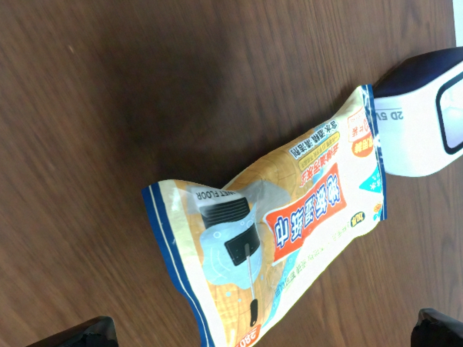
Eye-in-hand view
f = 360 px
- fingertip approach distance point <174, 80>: 0.151m.
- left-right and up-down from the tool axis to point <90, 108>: 0.095m to the left, then 0.045m up.
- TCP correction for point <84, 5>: 0.094m to the left, then 0.094m up.
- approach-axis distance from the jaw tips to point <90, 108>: 0.117m.
